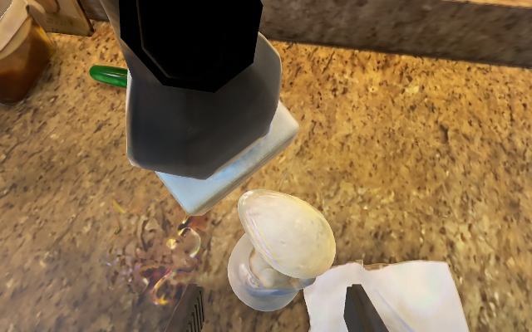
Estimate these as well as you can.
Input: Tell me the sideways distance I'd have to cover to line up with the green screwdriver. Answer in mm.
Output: 181 mm left
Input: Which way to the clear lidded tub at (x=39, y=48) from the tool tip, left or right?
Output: left
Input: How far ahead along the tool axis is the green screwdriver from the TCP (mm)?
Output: approx. 195 mm
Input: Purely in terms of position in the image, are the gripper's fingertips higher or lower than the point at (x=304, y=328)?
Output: higher
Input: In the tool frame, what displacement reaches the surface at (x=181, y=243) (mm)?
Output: 87 mm left; 40 mm down; 98 mm forward
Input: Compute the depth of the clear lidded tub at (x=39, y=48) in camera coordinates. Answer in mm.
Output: approx. 301 mm
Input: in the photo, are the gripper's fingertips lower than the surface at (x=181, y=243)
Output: yes
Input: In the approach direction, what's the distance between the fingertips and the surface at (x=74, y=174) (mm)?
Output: approx. 142 mm
